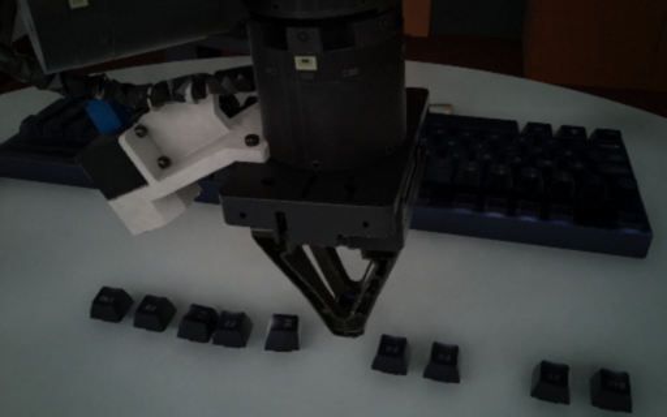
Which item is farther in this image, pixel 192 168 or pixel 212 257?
pixel 212 257

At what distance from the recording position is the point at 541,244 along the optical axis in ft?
1.343

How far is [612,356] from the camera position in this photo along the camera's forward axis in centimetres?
33.7

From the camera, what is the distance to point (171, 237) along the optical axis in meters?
0.424

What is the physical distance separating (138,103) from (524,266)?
239 millimetres

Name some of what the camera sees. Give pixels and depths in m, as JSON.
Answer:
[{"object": "black keyboard", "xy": [572, 171], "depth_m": 0.431}]

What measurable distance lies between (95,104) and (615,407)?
26.2 centimetres

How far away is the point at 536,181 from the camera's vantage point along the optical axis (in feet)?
1.376

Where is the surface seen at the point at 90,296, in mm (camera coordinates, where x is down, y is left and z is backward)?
(49, 135, -378)

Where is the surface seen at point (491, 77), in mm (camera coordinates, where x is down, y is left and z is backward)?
(-122, -147, -631)

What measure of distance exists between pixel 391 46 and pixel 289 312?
178mm

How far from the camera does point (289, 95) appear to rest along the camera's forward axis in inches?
9.31

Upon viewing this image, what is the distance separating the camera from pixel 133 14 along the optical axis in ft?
0.617

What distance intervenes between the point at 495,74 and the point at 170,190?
43.2 centimetres

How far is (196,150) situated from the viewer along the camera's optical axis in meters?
0.289

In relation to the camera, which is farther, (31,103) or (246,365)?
(31,103)

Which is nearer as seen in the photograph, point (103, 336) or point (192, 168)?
point (192, 168)

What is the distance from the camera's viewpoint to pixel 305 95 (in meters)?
0.234
